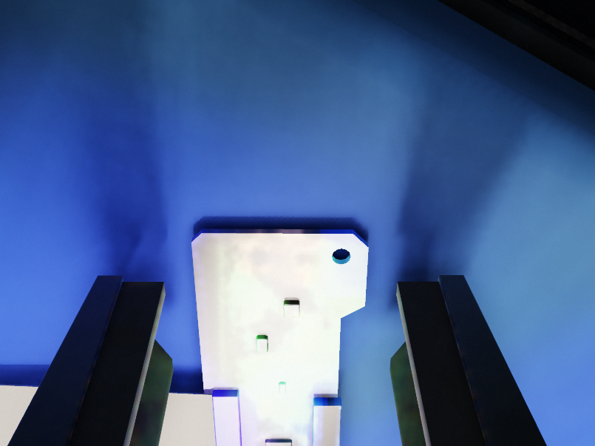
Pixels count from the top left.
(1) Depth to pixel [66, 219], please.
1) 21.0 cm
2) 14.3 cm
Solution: 2)
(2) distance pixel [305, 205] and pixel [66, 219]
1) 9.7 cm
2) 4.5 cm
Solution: 2)
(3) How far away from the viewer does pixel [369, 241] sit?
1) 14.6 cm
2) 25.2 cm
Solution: 1)
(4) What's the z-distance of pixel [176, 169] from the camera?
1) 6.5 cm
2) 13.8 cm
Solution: 2)
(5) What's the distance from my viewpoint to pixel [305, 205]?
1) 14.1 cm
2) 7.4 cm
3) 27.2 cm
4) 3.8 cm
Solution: 1)
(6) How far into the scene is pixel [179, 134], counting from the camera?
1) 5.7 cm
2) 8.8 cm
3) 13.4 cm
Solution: 3)
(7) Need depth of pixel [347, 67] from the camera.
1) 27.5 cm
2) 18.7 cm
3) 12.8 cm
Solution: 3)
